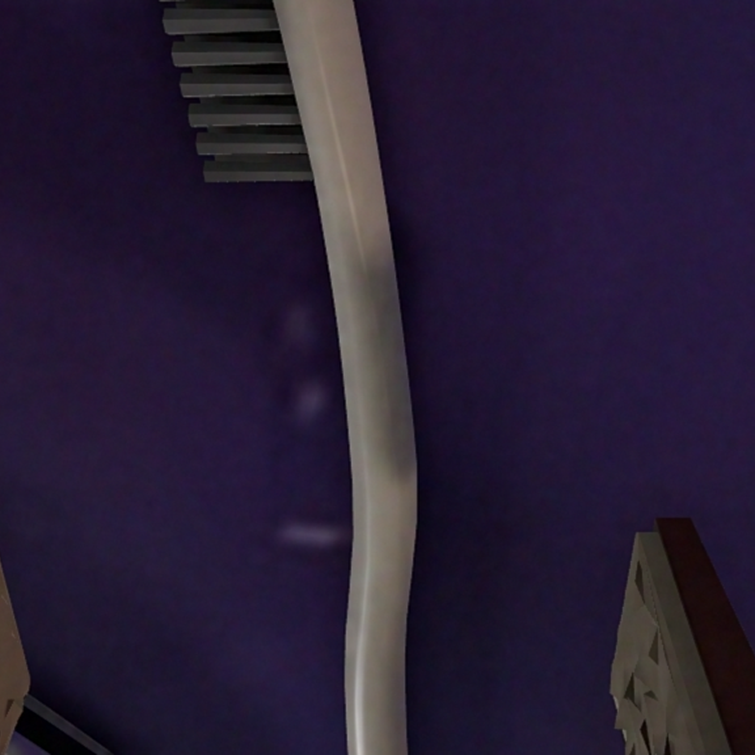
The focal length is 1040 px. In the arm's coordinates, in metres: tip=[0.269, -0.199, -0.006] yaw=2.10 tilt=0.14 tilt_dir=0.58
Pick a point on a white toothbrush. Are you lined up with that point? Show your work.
White toothbrush: pixel (257, 81)
Spot straight below the gripper: (326, 430)
Error right in the picture ≈ -0.003 m
Error up in the picture ≈ 0.050 m
Picture right, in the arm's axes = (cos(yaw), sin(yaw)) = (cos(2.10), sin(2.10)) = (-0.505, 0.863)
Picture up, in the arm's axes = (-sin(yaw), cos(yaw)) = (-0.863, -0.505)
Move = error right * picture right + error up * picture up = -0.003 * (-0.505, 0.863) + 0.050 * (-0.863, -0.505) = (-0.042, -0.028) m
Goal = tip + move = (0.269, -0.199) + (-0.042, -0.028) = (0.227, -0.227) m
Length of the move = sqrt((-0.042)^2 + (-0.028)^2) = 0.050 m
Lined up (within 0.02 m)? 0.050 >= 0.02, so no
